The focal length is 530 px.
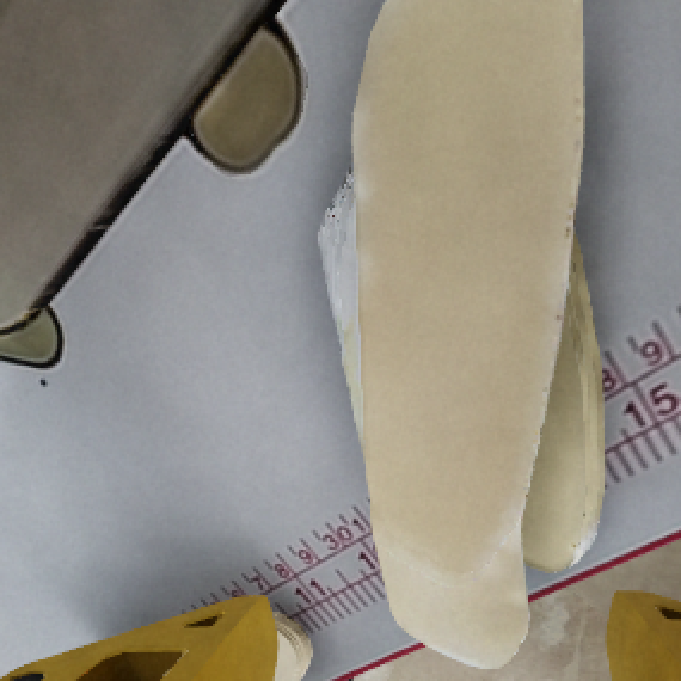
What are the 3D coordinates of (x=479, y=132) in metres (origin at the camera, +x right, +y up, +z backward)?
(0.020, 0.025, -0.079)

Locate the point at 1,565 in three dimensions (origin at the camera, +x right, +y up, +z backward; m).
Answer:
(-0.110, -0.080, -0.185)

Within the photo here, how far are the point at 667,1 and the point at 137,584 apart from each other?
0.186m

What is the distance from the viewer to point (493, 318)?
3.18 inches

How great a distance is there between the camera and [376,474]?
0.094m

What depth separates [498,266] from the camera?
80 millimetres

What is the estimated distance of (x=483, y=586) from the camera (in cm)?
8.8

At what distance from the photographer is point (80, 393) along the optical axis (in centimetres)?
15.5

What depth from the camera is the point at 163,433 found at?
0.147 meters

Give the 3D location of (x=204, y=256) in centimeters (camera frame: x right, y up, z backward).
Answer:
(-2.6, 1.3, -13.2)

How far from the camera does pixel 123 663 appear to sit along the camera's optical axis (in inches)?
2.79

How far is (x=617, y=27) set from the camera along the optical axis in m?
0.095

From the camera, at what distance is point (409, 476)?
0.091m
